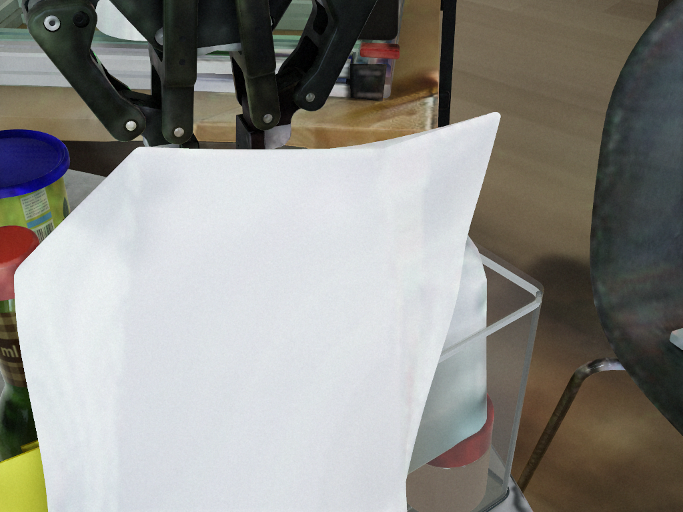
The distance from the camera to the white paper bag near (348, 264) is 0.244 m.
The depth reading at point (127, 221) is 0.206 m.
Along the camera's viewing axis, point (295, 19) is 1.039 m out.
